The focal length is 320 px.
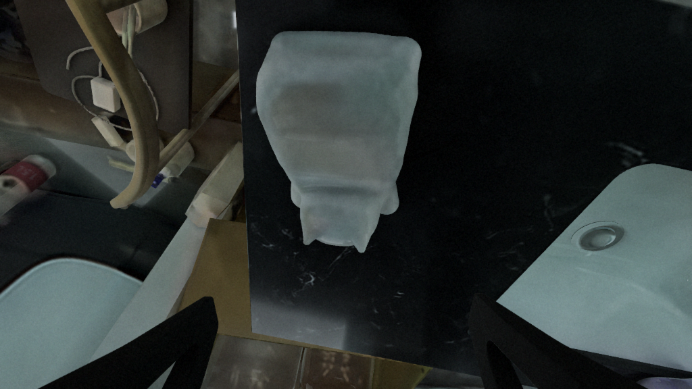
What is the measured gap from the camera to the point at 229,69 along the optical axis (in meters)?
1.125

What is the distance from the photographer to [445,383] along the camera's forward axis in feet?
3.302

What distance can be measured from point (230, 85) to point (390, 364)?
980 mm

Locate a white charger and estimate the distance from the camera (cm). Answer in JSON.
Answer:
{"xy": [107, 91], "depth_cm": 72.1}

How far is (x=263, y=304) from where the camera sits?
0.438 m

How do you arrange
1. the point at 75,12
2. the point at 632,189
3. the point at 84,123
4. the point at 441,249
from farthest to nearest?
the point at 84,123 > the point at 632,189 > the point at 75,12 > the point at 441,249

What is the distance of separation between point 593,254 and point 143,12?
0.850 meters

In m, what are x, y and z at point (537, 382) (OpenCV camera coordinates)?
(0.044, 0.043, 0.074)

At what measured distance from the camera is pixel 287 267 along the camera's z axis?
1.224 ft

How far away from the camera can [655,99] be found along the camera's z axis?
0.671ft

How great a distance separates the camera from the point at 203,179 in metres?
1.057

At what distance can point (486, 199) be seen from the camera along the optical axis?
273 millimetres

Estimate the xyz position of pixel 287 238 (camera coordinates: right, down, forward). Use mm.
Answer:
(-61, 46, 339)

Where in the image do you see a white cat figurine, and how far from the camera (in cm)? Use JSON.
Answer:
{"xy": [349, 148], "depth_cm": 17.0}

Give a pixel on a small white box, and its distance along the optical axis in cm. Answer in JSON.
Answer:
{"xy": [101, 125], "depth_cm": 92.4}

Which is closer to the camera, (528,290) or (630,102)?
(630,102)

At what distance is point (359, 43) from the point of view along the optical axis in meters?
0.180

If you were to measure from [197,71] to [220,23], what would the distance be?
0.171 meters

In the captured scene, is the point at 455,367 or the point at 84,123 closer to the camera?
the point at 455,367

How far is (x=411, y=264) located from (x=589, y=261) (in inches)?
14.93
